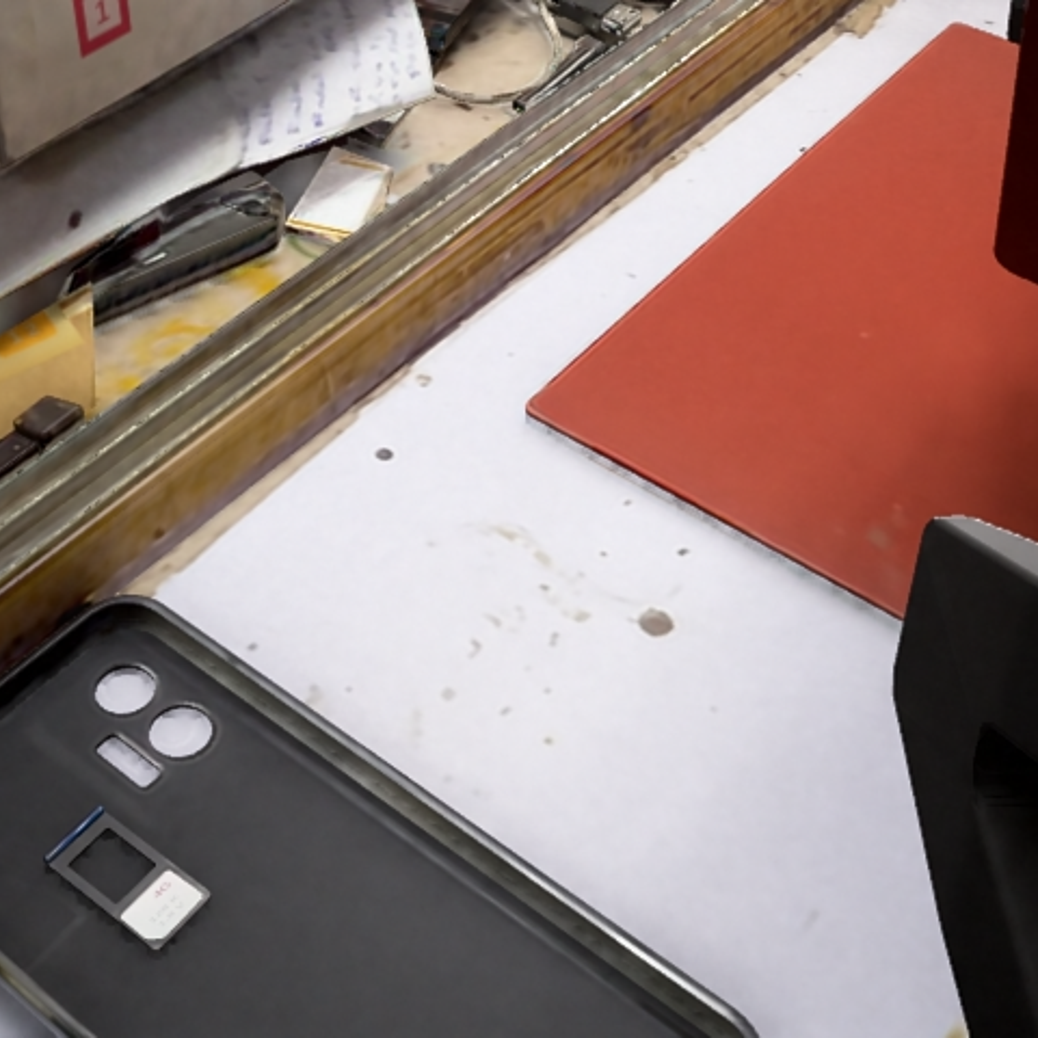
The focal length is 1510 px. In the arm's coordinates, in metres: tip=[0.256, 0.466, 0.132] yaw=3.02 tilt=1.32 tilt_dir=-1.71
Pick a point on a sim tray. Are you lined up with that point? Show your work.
Sim tray: pixel (178, 892)
Going straight down, the gripper lands: below the picture
Error right in the picture: about -0.029 m
Error up in the picture: about 0.083 m
Picture right, in the arm's axes = (cos(yaw), sin(yaw)) = (cos(3.02), sin(3.02)) = (-0.993, 0.121)
Picture up, in the arm's axes = (-sin(yaw), cos(yaw)) = (-0.121, -0.993)
Move = error right * picture right + error up * picture up = -0.029 * (-0.993, 0.121) + 0.083 * (-0.121, -0.993) = (0.019, -0.086) m
New position = tip + move = (0.256, 0.466) + (0.019, -0.086) = (0.275, 0.380) m
Distance to move = sqrt(0.019^2 + (-0.086)^2) = 0.088 m
Lined up (within 0.02 m)? 0.088 >= 0.02, so no
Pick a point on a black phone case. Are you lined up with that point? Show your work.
Black phone case: pixel (305, 928)
Going straight down, the gripper lands: below the picture
Error right in the picture: about -0.003 m
Error up in the picture: about 0.077 m
Picture right, in the arm's axes = (cos(yaw), sin(yaw)) = (cos(3.02), sin(3.02)) = (-0.993, 0.121)
Picture up, in the arm's axes = (-sin(yaw), cos(yaw)) = (-0.121, -0.993)
Move = error right * picture right + error up * picture up = -0.003 * (-0.993, 0.121) + 0.077 * (-0.121, -0.993) = (-0.006, -0.077) m
New position = tip + move = (0.256, 0.466) + (-0.006, -0.077) = (0.250, 0.389) m
Distance to move = sqrt((-0.006)^2 + (-0.077)^2) = 0.077 m
Lined up (within 0.02 m)? 0.077 >= 0.02, so no
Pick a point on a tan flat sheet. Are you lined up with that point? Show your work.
Tan flat sheet: pixel (52, 353)
Going straight down, the gripper lands: below the picture
Error right in the picture: about -0.072 m
Error up in the picture: about 0.217 m
Picture right, in the arm's axes = (cos(yaw), sin(yaw)) = (cos(3.02), sin(3.02)) = (-0.993, 0.121)
Picture up, in the arm's axes = (-sin(yaw), cos(yaw)) = (-0.121, -0.993)
Move = error right * picture right + error up * picture up = -0.072 * (-0.993, 0.121) + 0.217 * (-0.121, -0.993) = (0.045, -0.224) m
New position = tip + move = (0.256, 0.466) + (0.045, -0.224) = (0.301, 0.242) m
Distance to move = sqrt(0.045^2 + (-0.224)^2) = 0.228 m
Lined up (within 0.02 m)? 0.228 >= 0.02, so no
